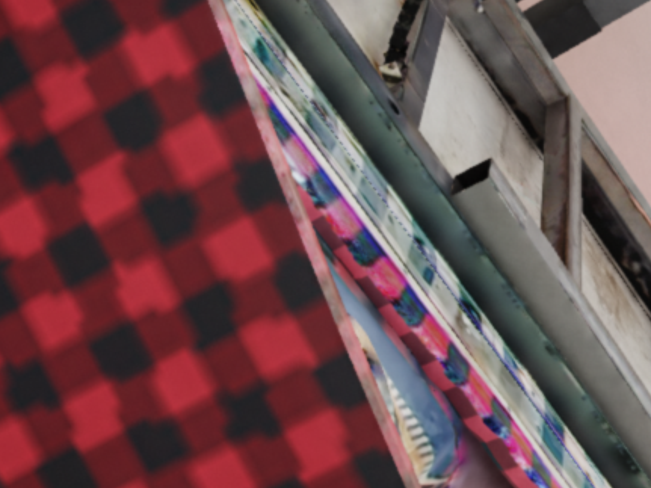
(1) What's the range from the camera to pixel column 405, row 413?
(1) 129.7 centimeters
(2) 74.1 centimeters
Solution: 2
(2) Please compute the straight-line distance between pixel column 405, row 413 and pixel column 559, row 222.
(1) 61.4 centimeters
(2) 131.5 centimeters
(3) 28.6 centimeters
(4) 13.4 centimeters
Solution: 3
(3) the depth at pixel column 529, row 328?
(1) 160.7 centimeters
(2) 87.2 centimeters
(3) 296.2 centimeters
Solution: 2
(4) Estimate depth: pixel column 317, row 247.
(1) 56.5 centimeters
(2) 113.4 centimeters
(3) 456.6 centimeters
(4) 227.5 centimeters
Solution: 1
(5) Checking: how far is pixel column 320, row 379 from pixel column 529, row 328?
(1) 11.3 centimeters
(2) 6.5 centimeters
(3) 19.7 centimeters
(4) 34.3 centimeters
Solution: 4
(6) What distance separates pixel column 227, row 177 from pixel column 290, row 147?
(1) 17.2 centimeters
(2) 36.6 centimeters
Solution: 1
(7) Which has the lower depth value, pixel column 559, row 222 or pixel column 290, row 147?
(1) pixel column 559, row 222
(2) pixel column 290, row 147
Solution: 2
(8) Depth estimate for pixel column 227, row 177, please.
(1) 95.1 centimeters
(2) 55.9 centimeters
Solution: 2
